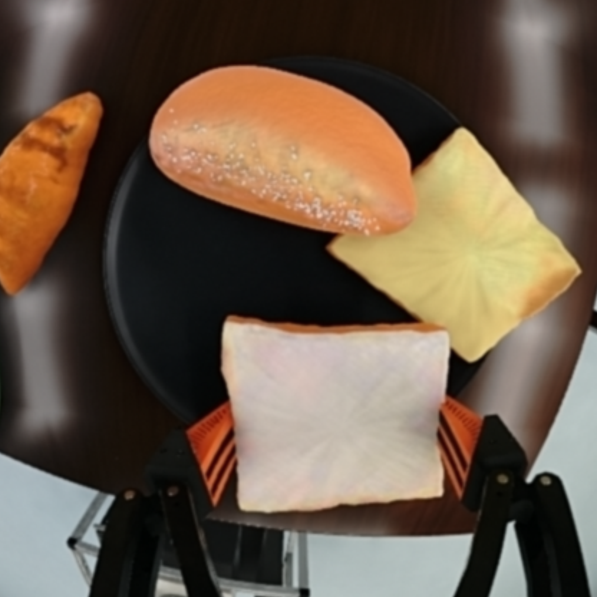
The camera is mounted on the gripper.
Could you check if the orange bread roll at (339, 158) is closer to the camera than 10 centimeters?
A: No B: Yes
A
Could you check if the yellow bread slice at (507, 256) is closer to the camera than 10 centimeters?
A: Yes B: No
B
Could you check if the point at (178, 22) is closer to the camera than 9.1 centimeters?
A: Yes B: No
B
Could you check if the point at (292, 329) is closer to the camera than 22 centimeters?
A: Yes B: No
A
Could you check if the point at (299, 523) is closer to the camera than 40 centimeters?
A: Yes B: No
A
Could you check if the orange croissant at (40, 205) is closer to the camera than 39 centimeters?
A: No B: Yes
B
What's the z-distance of the point at (408, 467) from the camera?
A: 17 centimeters B: 9 centimeters
A
From where this photo was taken, how far away is the point at (261, 425)?
A: 8 centimeters B: 35 centimeters C: 74 centimeters D: 17 centimeters
D
